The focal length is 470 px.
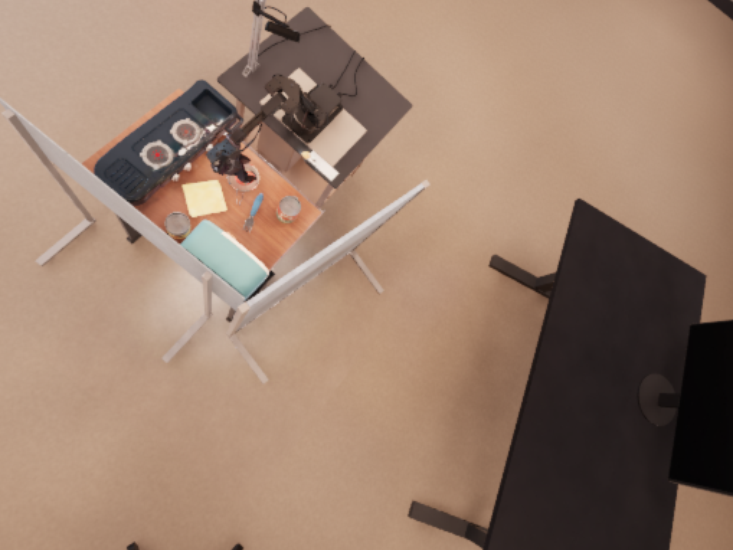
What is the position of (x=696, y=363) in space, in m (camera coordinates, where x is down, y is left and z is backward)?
(0.329, -1.232, -1.707)

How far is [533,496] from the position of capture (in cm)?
161.1

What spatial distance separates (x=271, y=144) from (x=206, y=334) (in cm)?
85.6

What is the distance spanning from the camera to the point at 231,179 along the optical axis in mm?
1517

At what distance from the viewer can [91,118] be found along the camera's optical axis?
211.7cm

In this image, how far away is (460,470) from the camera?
231.6 cm

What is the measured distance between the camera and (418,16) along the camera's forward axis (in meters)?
2.767

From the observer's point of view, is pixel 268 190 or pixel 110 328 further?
pixel 110 328

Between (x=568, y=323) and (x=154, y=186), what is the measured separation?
4.941 feet

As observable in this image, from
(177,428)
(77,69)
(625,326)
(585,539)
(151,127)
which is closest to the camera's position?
(151,127)

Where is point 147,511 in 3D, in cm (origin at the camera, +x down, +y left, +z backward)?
(90.1, 83.0, -191.6)

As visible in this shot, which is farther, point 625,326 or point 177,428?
point 177,428

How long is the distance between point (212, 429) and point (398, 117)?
146.7cm

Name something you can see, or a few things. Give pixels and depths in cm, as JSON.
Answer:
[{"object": "yellow square slab", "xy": [196, 197], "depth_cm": 146.9}, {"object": "dark toy stove", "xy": [166, 138], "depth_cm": 144.0}]

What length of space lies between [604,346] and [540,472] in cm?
55.4

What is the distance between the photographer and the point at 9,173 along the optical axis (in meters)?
1.988

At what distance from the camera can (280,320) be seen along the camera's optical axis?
2195 millimetres

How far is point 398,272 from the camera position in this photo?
2.414 metres
